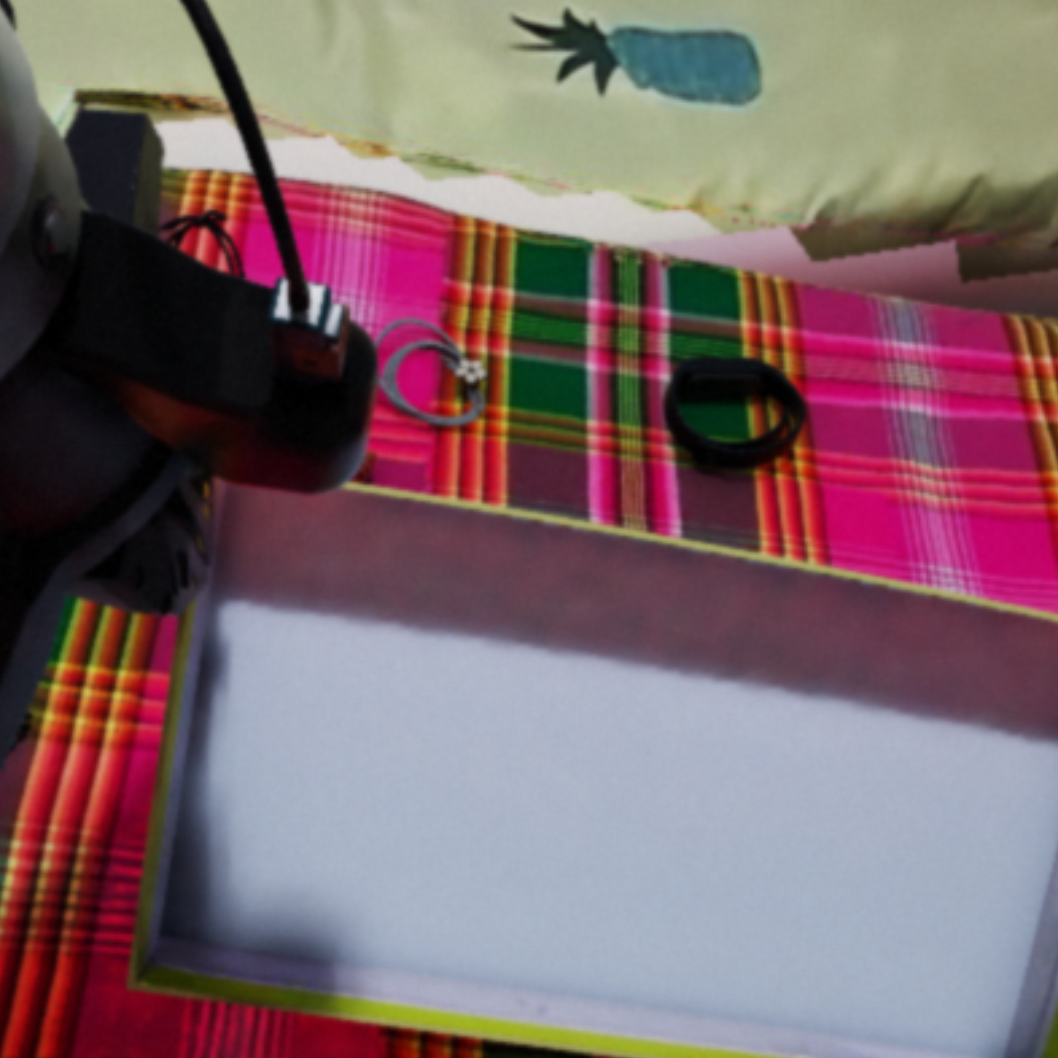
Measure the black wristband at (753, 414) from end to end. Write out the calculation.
Physical size ~ 6.7 cm
Opposite edges: (664, 414), (804, 414)
Size in pixels = 804 - 664 = 140 px
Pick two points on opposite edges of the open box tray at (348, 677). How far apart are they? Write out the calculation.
Physical size ~ 15.9 cm
Opposite edges: (612, 1054), (684, 538)
Size in pixels = sqrt((684 - 612)**2 + (1054 - 538)**2) = 521 px
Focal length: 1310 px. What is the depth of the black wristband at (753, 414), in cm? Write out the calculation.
Depth = focal length * physical size / size in pixels = 1310 * 6.7 / 140 = 62.7 cm
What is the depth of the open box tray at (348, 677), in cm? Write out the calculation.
Depth = focal length * physical size / size in pixels = 1310 * 15.9 / 521 = 40.0 cm
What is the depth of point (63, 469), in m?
0.242
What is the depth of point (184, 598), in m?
0.349
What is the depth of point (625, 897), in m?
0.416
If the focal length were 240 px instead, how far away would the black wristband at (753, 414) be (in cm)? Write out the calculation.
Depth = focal length * physical size / size in pixels = 240 * 6.7 / 140 = 11.5 cm
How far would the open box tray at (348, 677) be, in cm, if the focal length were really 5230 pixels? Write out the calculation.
Depth = focal length * physical size / size in pixels = 5230 * 15.9 / 521 = 159.6 cm
